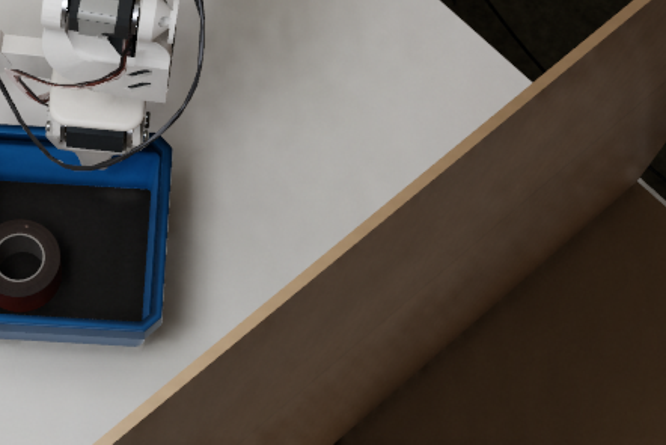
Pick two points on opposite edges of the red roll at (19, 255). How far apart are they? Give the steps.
True size ≈ 5.0 cm
Edges: (19, 218), (19, 311)
Apparent size = 311 − 218 = 93 px
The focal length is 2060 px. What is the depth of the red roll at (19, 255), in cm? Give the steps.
Depth = focal length × true size ÷ apparent size = 2060 × 5.0 ÷ 93 = 110.8 cm
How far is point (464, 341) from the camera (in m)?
1.13
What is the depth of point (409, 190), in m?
0.69
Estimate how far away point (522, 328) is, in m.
1.14
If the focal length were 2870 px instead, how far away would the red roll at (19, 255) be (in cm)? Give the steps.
Depth = focal length × true size ÷ apparent size = 2870 × 5.0 ÷ 93 = 154.3 cm
